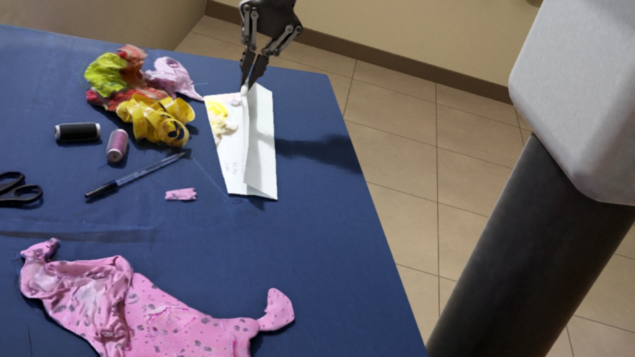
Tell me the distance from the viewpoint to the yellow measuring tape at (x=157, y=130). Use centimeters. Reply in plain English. Looks like 88.9 cm.
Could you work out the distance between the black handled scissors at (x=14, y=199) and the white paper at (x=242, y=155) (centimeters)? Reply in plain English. Estimated: 30.8 cm.
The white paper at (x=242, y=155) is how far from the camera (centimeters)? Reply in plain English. Roughly 93.4 cm.
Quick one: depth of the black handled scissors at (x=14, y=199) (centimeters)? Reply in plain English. Maybe 74.2 cm.
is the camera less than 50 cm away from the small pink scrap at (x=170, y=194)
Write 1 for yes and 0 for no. 0
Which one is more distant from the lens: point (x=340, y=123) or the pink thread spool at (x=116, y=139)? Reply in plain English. point (x=340, y=123)
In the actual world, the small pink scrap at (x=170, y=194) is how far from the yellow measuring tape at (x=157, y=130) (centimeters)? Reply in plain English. Around 11.0 cm.
